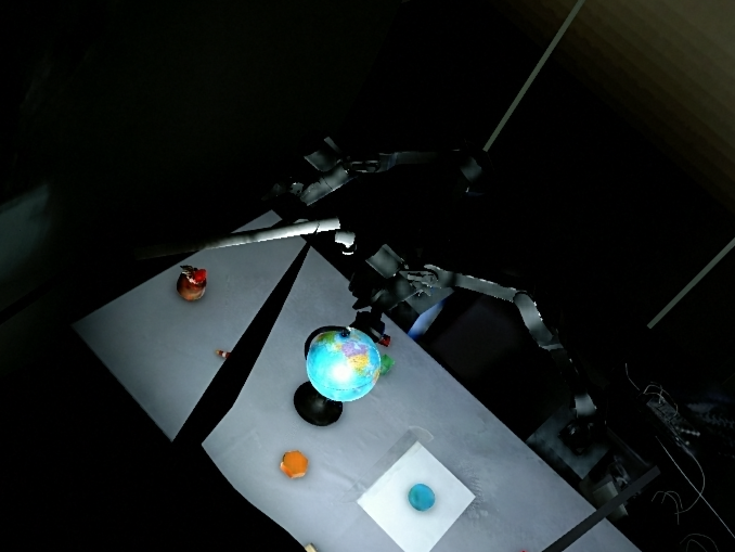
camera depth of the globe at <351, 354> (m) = 1.69
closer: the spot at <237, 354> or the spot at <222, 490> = spot at <237, 354>
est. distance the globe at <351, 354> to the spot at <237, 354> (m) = 0.57
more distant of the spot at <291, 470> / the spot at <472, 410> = spot at <472, 410>
